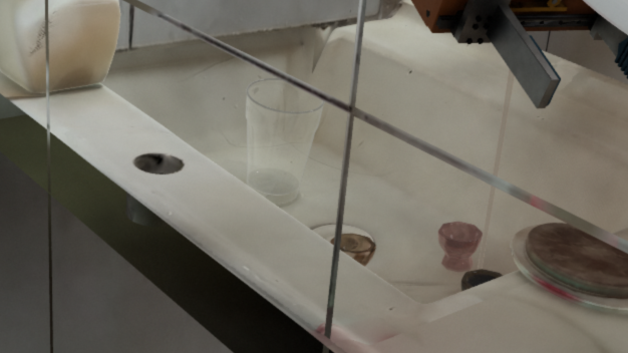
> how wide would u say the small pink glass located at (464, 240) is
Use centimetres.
For the small pink glass located at (464, 240), the width is 3.1 cm.
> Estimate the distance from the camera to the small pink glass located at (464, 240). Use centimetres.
The distance between the lens and the small pink glass located at (464, 240) is 80.1 cm.
